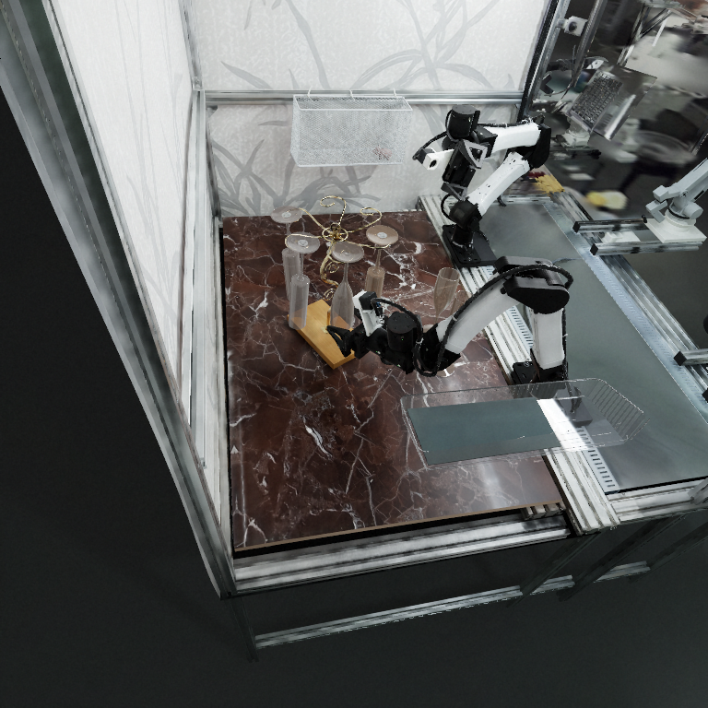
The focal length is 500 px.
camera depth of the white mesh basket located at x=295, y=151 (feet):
5.0
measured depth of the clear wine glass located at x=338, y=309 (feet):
3.7
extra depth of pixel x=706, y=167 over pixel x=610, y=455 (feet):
1.3
